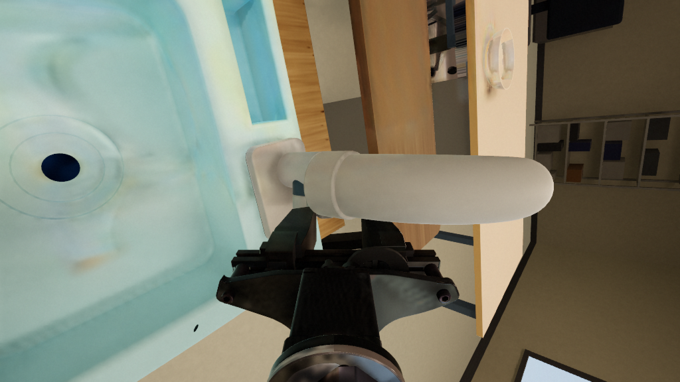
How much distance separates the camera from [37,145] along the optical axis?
0.571 ft

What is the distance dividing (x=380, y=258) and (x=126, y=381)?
0.563 ft

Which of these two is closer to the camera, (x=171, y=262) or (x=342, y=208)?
(x=342, y=208)

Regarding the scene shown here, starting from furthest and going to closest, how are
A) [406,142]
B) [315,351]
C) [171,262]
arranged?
[406,142], [171,262], [315,351]

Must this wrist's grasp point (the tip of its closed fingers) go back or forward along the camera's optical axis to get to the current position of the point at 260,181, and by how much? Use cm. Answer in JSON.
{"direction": "forward", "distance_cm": 2.9}

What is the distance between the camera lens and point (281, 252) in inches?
5.01

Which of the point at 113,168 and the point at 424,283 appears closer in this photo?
the point at 424,283

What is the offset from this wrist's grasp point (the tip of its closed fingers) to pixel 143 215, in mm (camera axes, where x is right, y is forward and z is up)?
(-149, 34, 2)

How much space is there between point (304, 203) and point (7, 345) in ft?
0.648

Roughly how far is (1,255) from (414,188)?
24.1 centimetres

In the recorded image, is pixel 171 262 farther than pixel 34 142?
Yes

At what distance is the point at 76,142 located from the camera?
0.611ft

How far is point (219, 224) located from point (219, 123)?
0.088 meters

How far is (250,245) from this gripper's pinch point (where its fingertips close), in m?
0.081

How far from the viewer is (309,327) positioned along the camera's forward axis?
3.50 inches

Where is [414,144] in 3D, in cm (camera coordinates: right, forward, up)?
(9.5, 36.0, 5.9)

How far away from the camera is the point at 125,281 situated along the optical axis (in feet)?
0.690

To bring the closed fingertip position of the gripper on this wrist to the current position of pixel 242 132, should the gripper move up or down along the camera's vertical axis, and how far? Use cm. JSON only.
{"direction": "up", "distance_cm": 6.3}

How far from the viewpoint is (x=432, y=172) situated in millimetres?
68

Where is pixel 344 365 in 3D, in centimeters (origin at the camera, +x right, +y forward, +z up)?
(0.1, 7.2, -4.5)

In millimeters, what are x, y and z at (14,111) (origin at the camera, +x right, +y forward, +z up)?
(-190, 165, 47)

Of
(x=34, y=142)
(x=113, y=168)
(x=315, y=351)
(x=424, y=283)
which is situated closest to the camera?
(x=315, y=351)

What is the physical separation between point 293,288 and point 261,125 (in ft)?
0.461

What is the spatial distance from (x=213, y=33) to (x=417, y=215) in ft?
0.620

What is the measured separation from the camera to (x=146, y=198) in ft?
0.707

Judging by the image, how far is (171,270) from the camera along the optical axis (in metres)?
0.232

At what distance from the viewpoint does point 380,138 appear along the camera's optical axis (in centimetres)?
30.8
